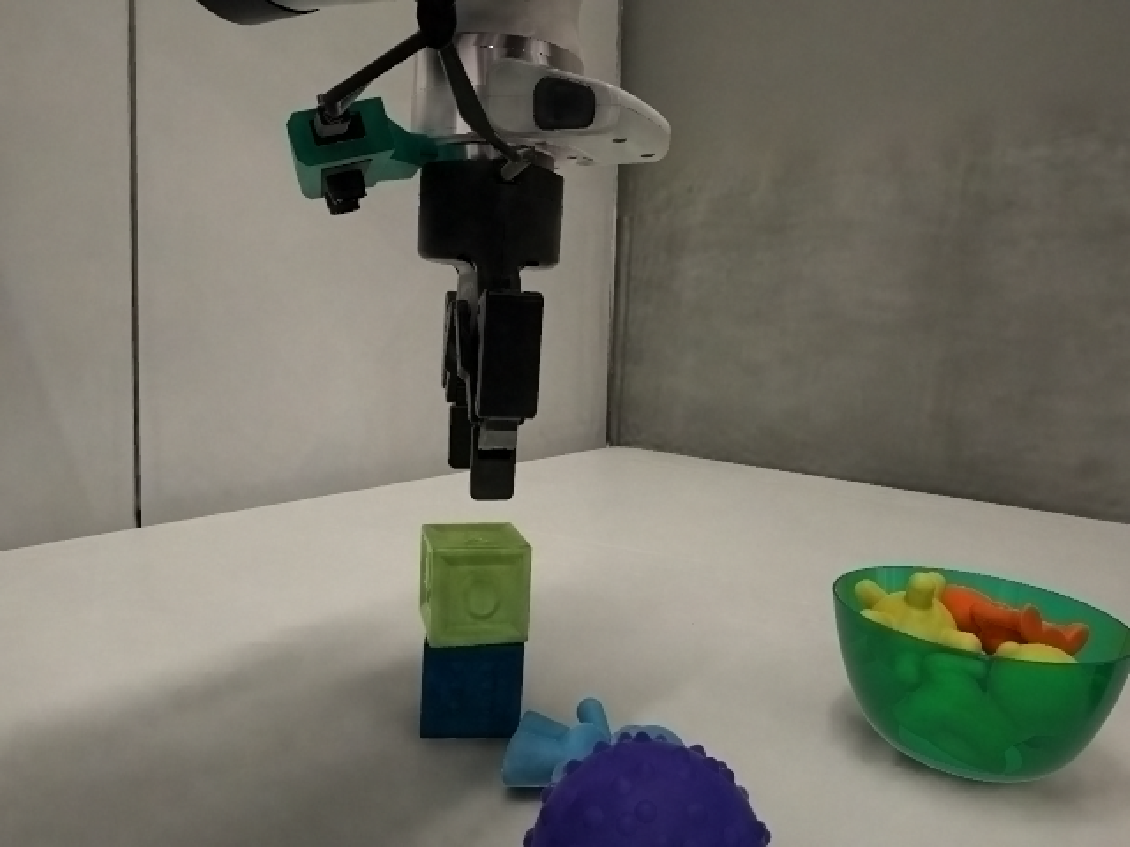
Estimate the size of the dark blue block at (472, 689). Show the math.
Real size ≈ 5.4 cm
Opposite edges: (421, 687), (522, 691)
Size in the image = √((522 − 421)² + (691 − 687)²) = 101 px
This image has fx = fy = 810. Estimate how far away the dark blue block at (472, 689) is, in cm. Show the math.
Depth = focal length × real size / size in the image = 810 × 5.4 / 101 = 43.3 cm
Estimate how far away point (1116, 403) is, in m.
1.084
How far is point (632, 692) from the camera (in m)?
0.505
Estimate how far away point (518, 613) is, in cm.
43.5
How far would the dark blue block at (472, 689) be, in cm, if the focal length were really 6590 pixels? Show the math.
Depth = focal length × real size / size in the image = 6590 × 5.4 / 101 = 352.3 cm
